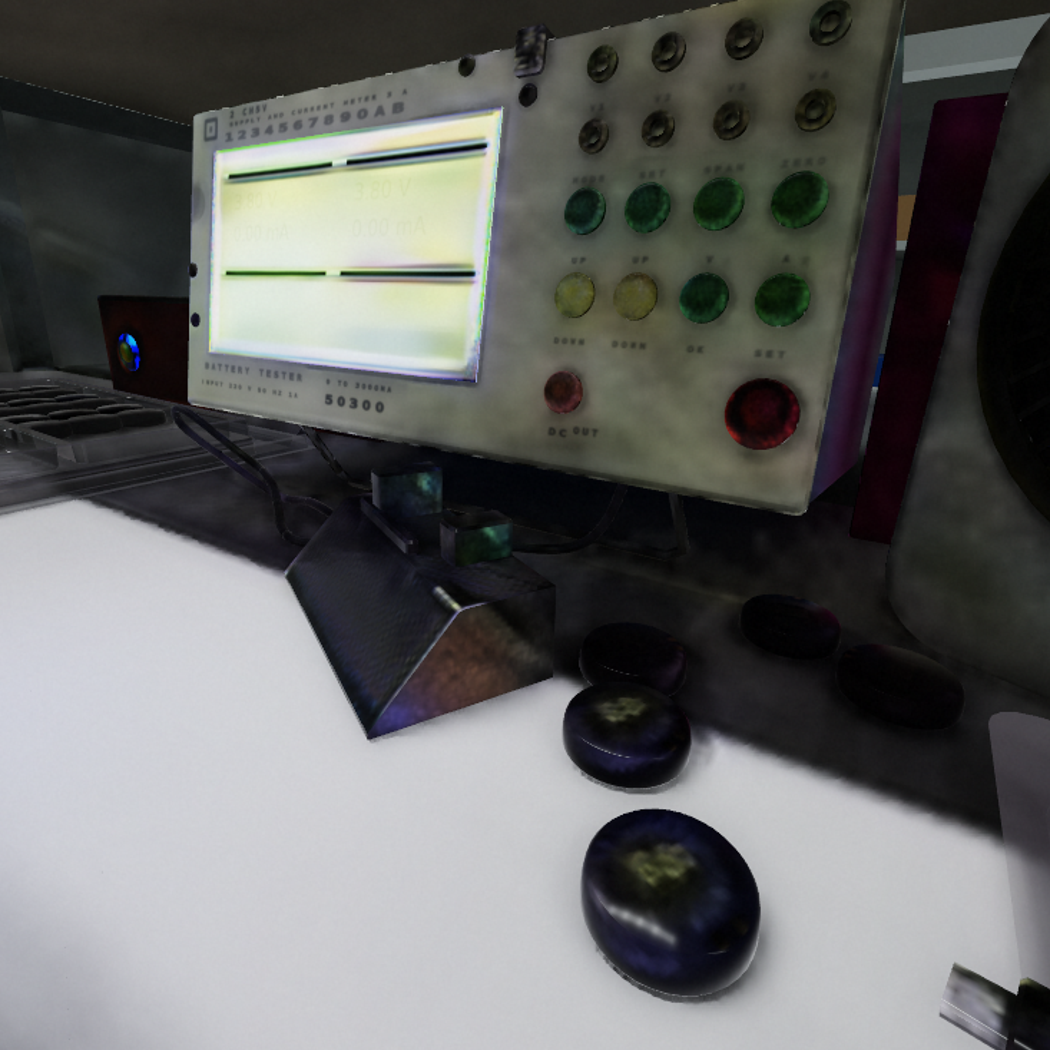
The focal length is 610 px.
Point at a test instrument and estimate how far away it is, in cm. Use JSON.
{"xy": [575, 212], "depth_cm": 18.9}
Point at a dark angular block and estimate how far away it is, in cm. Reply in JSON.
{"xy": [450, 638], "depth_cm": 15.6}
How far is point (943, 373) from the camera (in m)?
0.19
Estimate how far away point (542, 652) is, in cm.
17.4
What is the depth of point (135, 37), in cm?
63.2
